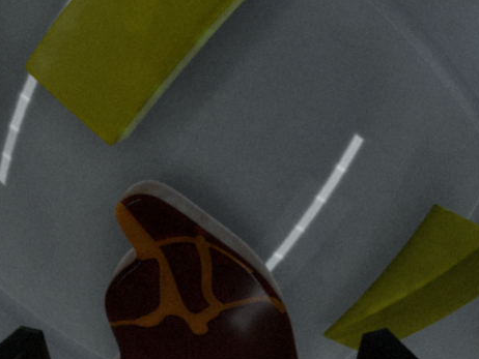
Operator: Is the gripper going to be short of the point at (254, 252) even after moving 2 centimetres in the direction it points?
Robot: No.
Operator: How big a vertical shift, in the tool frame, aims the gripper at the point at (254, 252), in cm?
Robot: Nudge it 2.7 centimetres up.
Operator: lateral offset of the point at (363, 315) from the gripper fingers, in cm?
Robot: 5.1 centimetres right to line up with the point at (363, 315).
Operator: Quick check: fingertips to the point at (363, 315), along the approach axis, how far, in cm?
Robot: Still 0.8 centimetres.
Operator: Work out how far left or right the point at (254, 252) is from the claw. Give it in cm.
Robot: It comes to 1.4 centimetres right.
Operator: how far is the point at (363, 315) off the gripper line vertically in the hand cam
Give it in cm.
Robot: Just 0.2 centimetres up.
